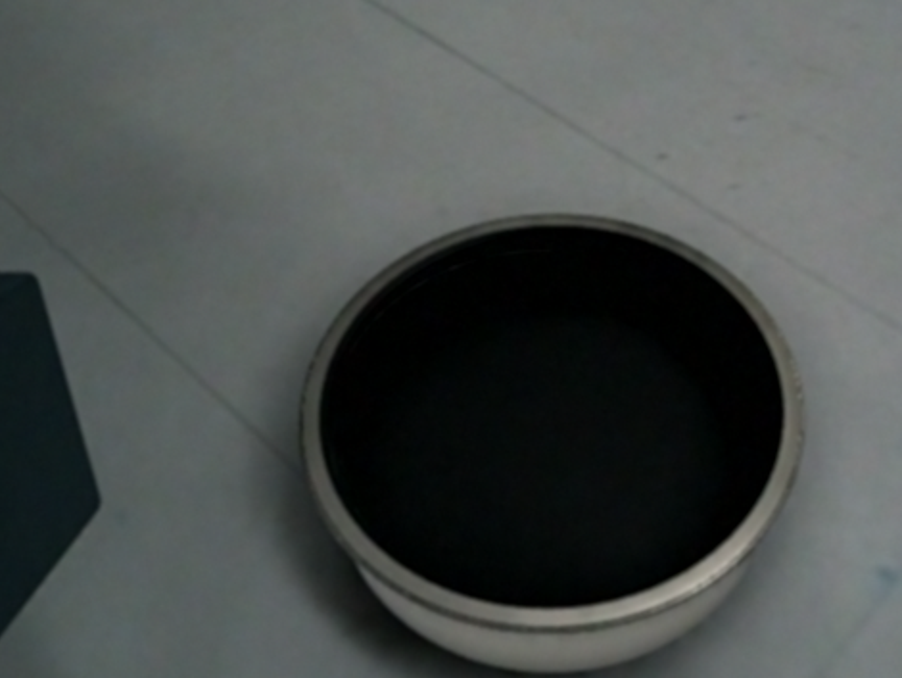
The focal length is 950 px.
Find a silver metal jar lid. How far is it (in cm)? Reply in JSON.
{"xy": [538, 369], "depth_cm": 16.1}
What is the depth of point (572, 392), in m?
0.158
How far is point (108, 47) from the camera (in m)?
0.221
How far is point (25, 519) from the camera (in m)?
0.071
